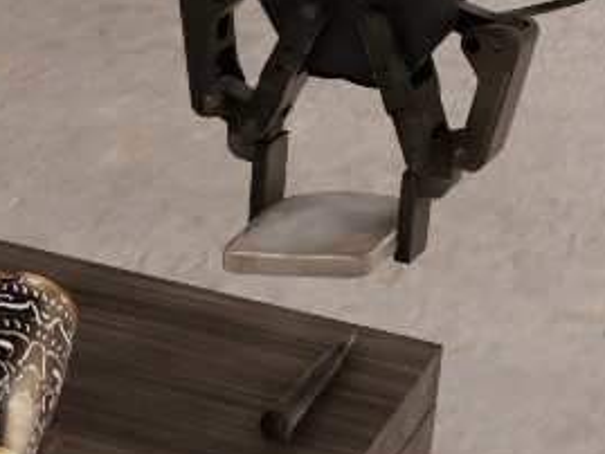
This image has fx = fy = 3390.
depth of the grey whetstone @ (x=289, y=243): 1.30 metres
depth to the spot at pixel (x=97, y=423): 1.34 metres
camera range to the dark chisel @ (x=273, y=428): 1.34 metres
distance from camera to the spot at pixel (x=381, y=219): 1.34 metres
viewer distance to the spot at pixel (x=212, y=448): 1.33 metres
depth to the spot at pixel (x=16, y=120): 2.45 metres
depth to the spot at pixel (x=23, y=219): 2.29 metres
